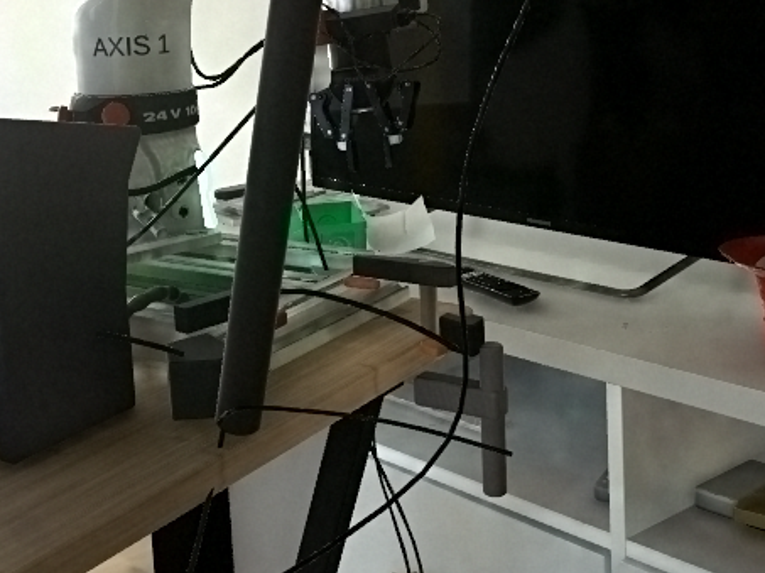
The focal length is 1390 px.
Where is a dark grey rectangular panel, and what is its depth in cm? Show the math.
Position in the image: (70, 210)
Opposite edges: (27, 458), (35, 120)
Size in pixels = √((35 − 27)² + (458 − 120)²) = 338 px
Actual size ≈ 23.2 cm
Depth = focal length × actual size ÷ size in pixels = 1390 × 23.2 ÷ 338 = 95.4 cm
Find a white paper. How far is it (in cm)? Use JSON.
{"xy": [384, 230], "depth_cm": 194.3}
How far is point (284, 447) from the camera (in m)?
1.006
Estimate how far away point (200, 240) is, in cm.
126.8
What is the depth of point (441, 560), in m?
1.683
